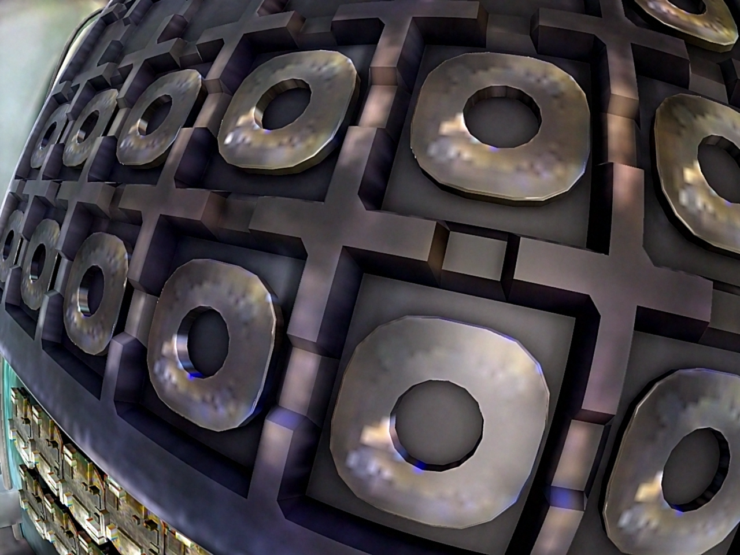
Operator: The metallic ring at pixel column 568, row 126 or the spot at column 25, row 107, which one's closer?
Robot: The metallic ring at pixel column 568, row 126
Operator: Distance between the spot at column 225, row 154 and the metallic ring at pixel column 568, row 126 please
Robot: 0.099 metres
Operator: If I'm looking through this camera, how far away is the spot at column 136, row 336?
Robot: 0.105 metres
Operator: Work out how far the spot at column 136, row 336 is from the spot at column 111, row 490.
Robot: 0.102 metres
Operator: Find the distance between the spot at column 111, row 490 and the camera.
Robot: 0.132 metres
